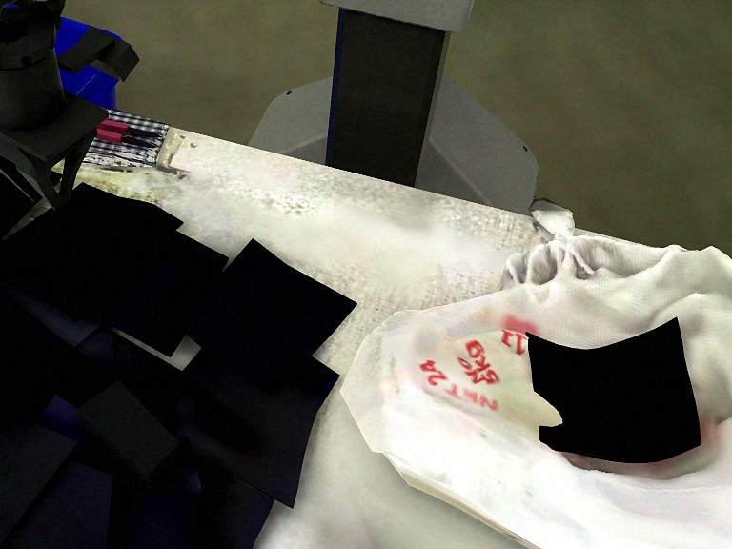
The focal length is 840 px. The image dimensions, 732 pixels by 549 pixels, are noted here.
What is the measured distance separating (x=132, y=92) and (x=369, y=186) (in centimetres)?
139.4

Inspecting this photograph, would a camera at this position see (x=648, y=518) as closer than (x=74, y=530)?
No

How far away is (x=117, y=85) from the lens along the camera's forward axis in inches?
79.98

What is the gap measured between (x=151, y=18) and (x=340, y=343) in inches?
70.76

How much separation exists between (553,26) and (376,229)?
1.82 m

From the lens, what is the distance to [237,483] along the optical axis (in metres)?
0.58

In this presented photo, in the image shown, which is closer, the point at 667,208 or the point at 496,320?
the point at 496,320

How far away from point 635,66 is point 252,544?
2.06 metres

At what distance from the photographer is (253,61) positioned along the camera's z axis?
214.5 centimetres

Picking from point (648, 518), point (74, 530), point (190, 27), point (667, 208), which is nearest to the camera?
point (74, 530)

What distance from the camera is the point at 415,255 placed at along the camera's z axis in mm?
745

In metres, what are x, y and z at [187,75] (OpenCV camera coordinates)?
(-0.444, -0.494, 2.082)

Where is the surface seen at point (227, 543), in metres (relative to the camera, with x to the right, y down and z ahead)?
(-0.090, 0.175, 0.547)

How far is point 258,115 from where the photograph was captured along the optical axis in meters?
2.01

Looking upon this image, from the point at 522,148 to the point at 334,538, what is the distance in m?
1.00

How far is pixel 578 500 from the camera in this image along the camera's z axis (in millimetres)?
544

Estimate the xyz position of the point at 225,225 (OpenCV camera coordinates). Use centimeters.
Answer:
(-12.5, -4.4, 74.5)

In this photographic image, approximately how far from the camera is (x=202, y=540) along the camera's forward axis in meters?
0.53

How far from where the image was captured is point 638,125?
213.2 cm

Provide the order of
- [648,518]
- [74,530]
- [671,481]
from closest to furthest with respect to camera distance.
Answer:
[74,530] → [648,518] → [671,481]

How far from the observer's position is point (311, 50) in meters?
2.20

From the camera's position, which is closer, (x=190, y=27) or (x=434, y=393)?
(x=434, y=393)

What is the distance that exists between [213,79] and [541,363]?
1624 millimetres
